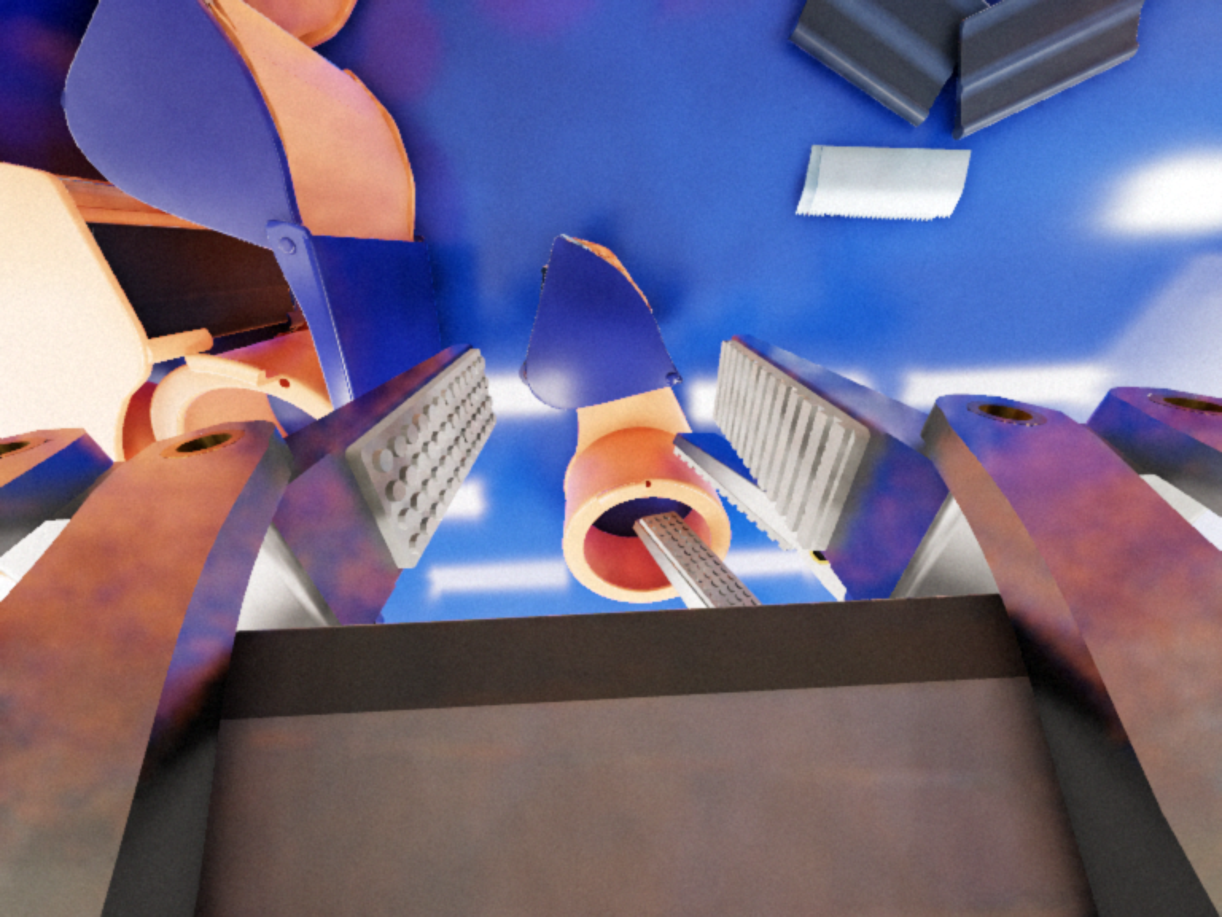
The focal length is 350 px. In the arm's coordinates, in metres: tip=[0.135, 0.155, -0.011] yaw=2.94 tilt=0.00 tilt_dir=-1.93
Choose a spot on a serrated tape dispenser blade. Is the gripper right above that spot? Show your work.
Serrated tape dispenser blade: pixel (918, 185)
Spot straight below the gripper: (604, 375)
Offset right in the picture ≈ 0.116 m
Offset up in the picture ≈ 0.049 m
Picture right, in the arm's axes = (cos(yaw), sin(yaw)) = (cos(2.94), sin(2.94)) = (-0.980, 0.200)
Picture up, in the arm's axes = (-sin(yaw), cos(yaw)) = (-0.200, -0.980)
Move = offset right × picture right + offset up × picture up = 0.116 × (-0.980, 0.200) + 0.049 × (-0.200, -0.980) = (-0.123, -0.025) m
Goal = tip + move = (0.135, 0.155) + (-0.123, -0.025) = (0.012, 0.130) m
Distance to move = √((-0.123)² + (-0.025)²) = 0.126 m
Lined up (within 0.02 m)? 0.126 ≥ 0.02, so no
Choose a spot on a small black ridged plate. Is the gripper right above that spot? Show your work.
Small black ridged plate: pixel (1041, 40)
Spot straight below the gripper: (604, 375)
Offset right in the picture ≈ 0.142 m
Offset up in the picture ≈ 0.085 m
Picture right, in the arm's axes = (cos(yaw), sin(yaw)) = (cos(2.94), sin(2.94)) = (-0.980, 0.200)
Picture up, in the arm's axes = (-sin(yaw), cos(yaw)) = (-0.200, -0.980)
Move = offset right × picture right + offset up × picture up = 0.142 × (-0.980, 0.200) + 0.085 × (-0.200, -0.980) = (-0.156, -0.055) m
Goal = tip + move = (0.135, 0.155) + (-0.156, -0.055) = (-0.021, 0.100) m
Distance to move = √((-0.156)² + (-0.055)²) = 0.165 m
Lined up (within 0.02 m)? 0.165 ≥ 0.02, so no
